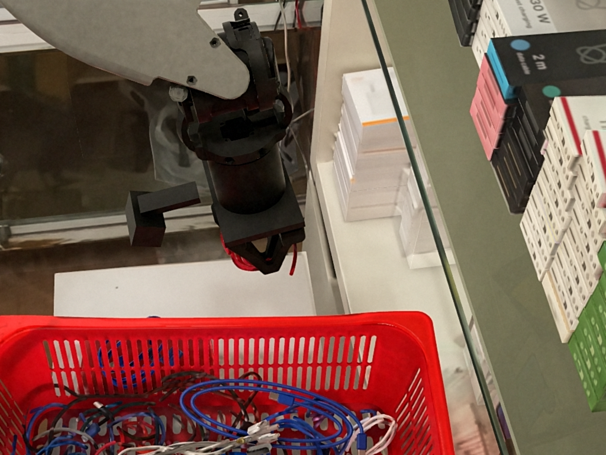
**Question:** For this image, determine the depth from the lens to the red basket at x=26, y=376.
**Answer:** Measured from the camera, the red basket at x=26, y=376 is 0.91 meters away.

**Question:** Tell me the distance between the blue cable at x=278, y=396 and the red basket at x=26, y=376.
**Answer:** The segment joining the blue cable at x=278, y=396 and the red basket at x=26, y=376 has a length of 0.24 meters.

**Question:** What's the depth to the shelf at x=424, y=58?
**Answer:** The camera's distance to the shelf at x=424, y=58 comes out to 0.98 meters.

